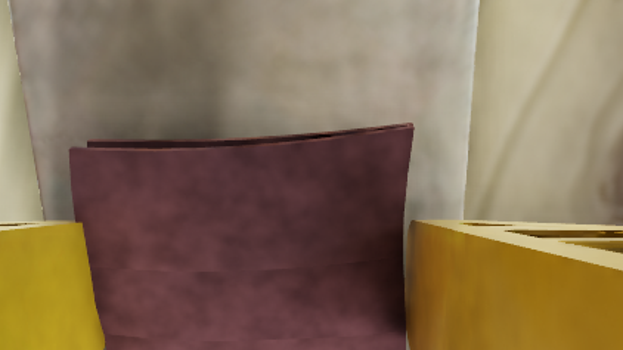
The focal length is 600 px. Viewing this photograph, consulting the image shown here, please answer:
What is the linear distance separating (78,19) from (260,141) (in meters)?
0.039

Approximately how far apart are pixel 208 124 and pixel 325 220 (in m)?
0.032

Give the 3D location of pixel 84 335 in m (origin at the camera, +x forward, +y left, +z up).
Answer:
(0.071, 0.027, -0.019)

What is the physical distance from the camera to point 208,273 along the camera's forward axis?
7.1 cm

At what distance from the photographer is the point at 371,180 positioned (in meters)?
0.068

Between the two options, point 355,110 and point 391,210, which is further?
point 355,110

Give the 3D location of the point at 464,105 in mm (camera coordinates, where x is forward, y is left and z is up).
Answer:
(92, -24, 11)

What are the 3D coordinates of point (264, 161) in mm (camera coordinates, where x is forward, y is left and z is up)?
(66, 5, 1)

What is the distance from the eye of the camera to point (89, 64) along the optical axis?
0.090 metres

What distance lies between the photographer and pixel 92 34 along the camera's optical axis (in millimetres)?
89

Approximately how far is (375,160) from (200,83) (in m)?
0.036

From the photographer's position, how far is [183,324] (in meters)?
0.074

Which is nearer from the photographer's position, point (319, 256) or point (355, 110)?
point (319, 256)

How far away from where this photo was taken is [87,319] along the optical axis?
7.1 centimetres

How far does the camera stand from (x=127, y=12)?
8.8cm

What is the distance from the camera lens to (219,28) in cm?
8.8

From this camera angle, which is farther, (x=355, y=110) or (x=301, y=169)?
(x=355, y=110)

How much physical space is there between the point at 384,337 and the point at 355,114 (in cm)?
3.5

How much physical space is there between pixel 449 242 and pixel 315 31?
0.149ft

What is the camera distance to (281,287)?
0.072 meters
